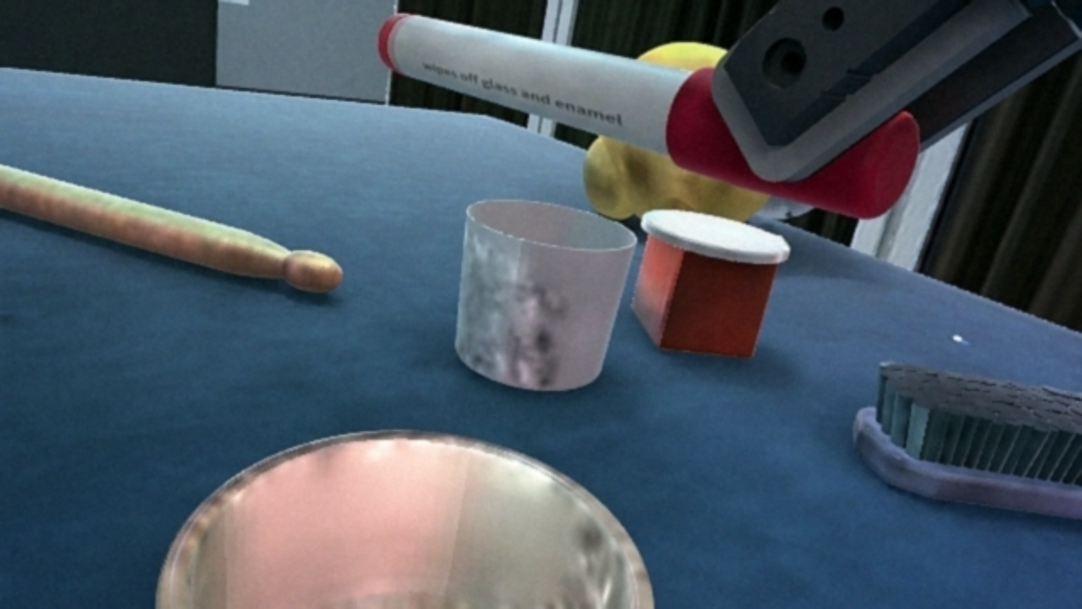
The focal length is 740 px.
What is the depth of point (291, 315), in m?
0.24
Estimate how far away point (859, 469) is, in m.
0.21
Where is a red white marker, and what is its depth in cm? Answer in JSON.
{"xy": [636, 88], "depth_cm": 13.6}
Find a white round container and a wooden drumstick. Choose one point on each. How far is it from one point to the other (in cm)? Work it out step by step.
White round container: pixel (550, 337), depth: about 21.4 cm
Wooden drumstick: pixel (125, 219), depth: about 26.8 cm
Difference across the image: about 15.9 cm
Depth difference = 26.8 - 21.4 = 5.4 cm
Total distance = sqrt(difference across the image^2 + depth difference^2) = sqrt(15.9^2 + 5.4^2) = 16.8 cm
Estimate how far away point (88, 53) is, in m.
1.09
